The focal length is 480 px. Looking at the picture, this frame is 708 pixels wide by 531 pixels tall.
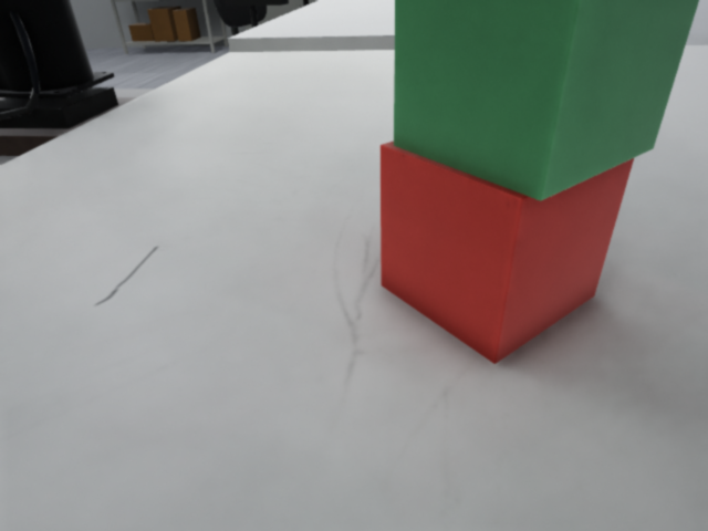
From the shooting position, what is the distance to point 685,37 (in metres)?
0.114

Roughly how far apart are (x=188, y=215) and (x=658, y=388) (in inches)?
7.42

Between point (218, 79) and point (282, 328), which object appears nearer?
point (282, 328)

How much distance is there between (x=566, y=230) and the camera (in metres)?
0.126

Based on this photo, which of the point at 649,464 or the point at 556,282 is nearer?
the point at 649,464

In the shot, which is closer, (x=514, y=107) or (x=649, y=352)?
(x=514, y=107)

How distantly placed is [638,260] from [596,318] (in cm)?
4.3

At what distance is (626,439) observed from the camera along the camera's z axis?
0.368 feet

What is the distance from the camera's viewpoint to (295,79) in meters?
0.456

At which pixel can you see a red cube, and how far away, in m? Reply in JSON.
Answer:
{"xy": [444, 228], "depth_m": 0.131}

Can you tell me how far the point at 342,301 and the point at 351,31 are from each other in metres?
0.650

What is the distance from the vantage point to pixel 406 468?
0.108 metres

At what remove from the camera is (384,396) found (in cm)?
12.6

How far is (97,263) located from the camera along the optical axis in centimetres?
18.6

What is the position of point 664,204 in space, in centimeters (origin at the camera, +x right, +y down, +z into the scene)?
(13.6, -2.7, 21.2)

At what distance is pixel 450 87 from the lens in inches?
4.52

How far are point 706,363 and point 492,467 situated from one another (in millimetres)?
72

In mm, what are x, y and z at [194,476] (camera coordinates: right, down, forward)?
(-36, 47, 108)
